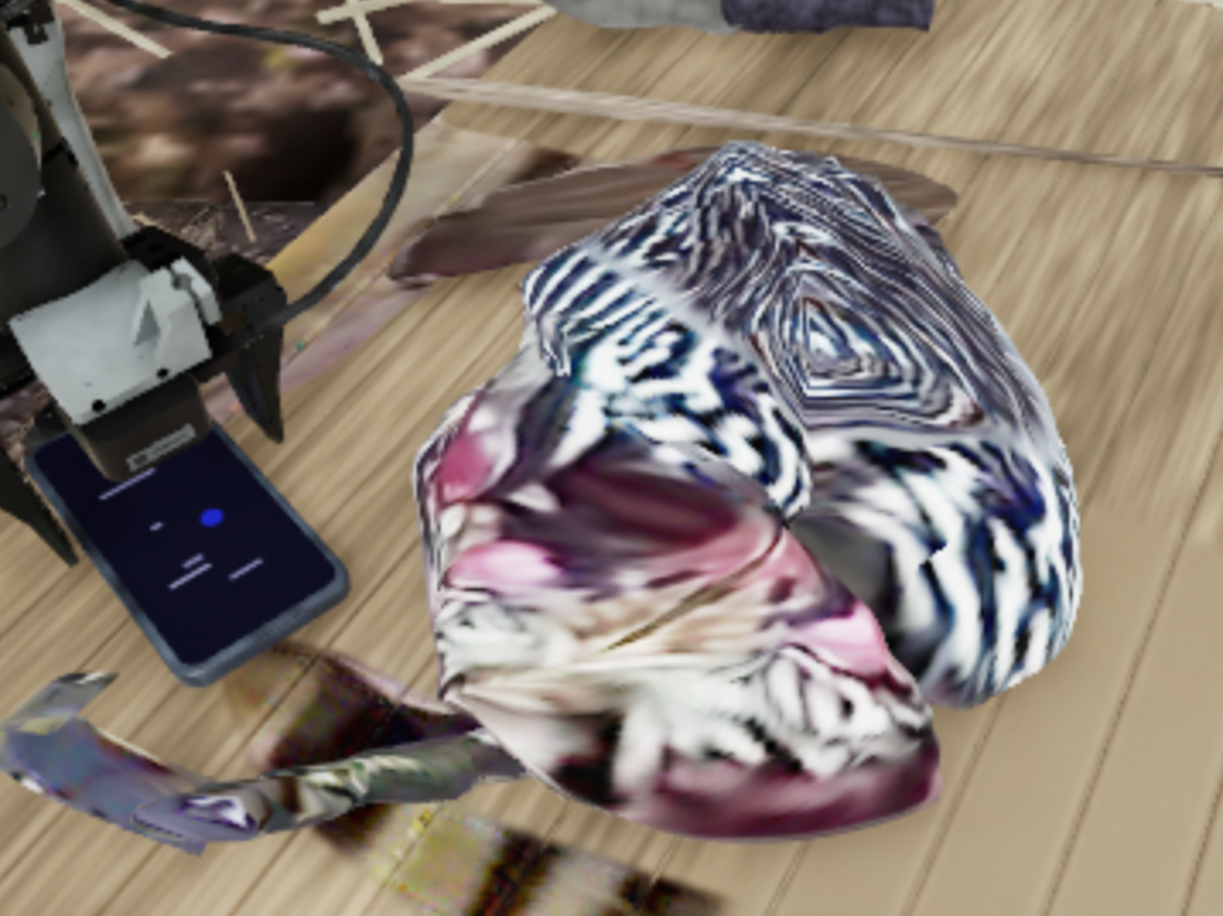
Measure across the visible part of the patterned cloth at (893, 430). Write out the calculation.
Real size ≈ 23.1 cm
Edges: (639, 205), (1079, 595)
Size in pixels = √((1079 - 639)² + (595 - 205)²) = 588 px
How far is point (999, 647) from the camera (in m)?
0.481
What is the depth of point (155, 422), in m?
0.446
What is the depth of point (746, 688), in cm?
42.8
